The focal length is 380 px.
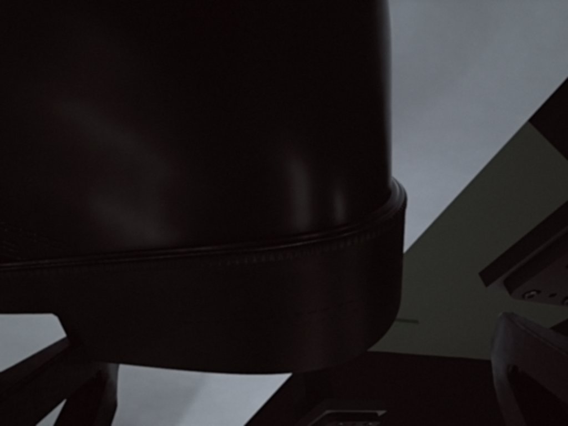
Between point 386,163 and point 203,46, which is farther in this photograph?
point 386,163

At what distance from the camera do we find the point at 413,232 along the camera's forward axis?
0.233 meters

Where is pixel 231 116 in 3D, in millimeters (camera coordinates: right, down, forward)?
(-9, -16, 64)

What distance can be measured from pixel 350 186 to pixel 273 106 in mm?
21

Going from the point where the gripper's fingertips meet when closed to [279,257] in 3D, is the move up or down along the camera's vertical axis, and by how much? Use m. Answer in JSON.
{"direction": "up", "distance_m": 0.023}

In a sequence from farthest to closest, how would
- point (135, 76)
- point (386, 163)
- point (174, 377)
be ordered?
point (174, 377) > point (386, 163) > point (135, 76)

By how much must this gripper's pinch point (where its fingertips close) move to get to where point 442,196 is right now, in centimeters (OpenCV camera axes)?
(8.4, -4.1, 11.7)

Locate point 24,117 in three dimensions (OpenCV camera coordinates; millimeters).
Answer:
(-41, -15, 61)

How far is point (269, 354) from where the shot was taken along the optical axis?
0.250 feet

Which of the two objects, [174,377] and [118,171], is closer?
[118,171]

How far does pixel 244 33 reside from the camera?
6.3cm

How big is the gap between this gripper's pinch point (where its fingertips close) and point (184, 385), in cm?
32.0

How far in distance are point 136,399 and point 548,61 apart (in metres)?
0.421

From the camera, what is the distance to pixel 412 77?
15.8cm

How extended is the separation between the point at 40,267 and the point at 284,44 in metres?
0.062

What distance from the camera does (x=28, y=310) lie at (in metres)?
0.079

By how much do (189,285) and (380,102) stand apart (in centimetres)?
5.2

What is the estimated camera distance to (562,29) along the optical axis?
0.150 metres

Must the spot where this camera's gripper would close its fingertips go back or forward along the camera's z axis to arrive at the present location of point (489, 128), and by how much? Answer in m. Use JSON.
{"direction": "forward", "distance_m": 0.086}

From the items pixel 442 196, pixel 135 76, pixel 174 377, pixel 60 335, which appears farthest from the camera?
pixel 174 377

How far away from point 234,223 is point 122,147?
0.023 m

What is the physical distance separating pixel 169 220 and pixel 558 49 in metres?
0.173

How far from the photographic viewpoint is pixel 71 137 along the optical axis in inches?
2.45

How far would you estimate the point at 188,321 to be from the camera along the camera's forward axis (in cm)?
7.5

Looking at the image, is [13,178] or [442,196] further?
[442,196]

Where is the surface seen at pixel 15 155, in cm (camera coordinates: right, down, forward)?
(-4.5, -1.0, 6.3)

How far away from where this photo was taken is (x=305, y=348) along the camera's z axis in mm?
77
